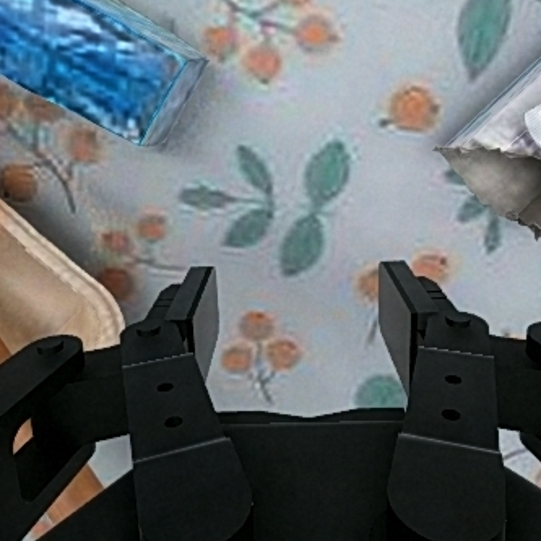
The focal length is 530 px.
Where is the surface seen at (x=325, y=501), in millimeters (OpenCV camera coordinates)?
(7, 28, 71)

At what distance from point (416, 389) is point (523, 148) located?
7.17 inches

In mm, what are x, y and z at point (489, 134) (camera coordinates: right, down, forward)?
(98, -62, 228)

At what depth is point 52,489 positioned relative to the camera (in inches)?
4.12

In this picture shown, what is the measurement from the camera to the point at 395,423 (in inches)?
3.35

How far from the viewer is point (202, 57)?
0.24 metres

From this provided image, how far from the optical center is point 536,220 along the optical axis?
0.836 ft

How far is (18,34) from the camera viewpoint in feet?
0.70

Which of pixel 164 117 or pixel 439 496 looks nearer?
pixel 439 496

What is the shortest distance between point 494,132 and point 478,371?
17.5 cm

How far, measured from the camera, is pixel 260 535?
0.07 meters

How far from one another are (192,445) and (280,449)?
0.047 feet

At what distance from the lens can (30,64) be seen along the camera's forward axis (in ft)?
0.71

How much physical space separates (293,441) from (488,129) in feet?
0.64

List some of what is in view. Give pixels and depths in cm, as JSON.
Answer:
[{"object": "blue box", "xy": [41, 44], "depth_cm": 21.3}]

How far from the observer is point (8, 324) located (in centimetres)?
31.1
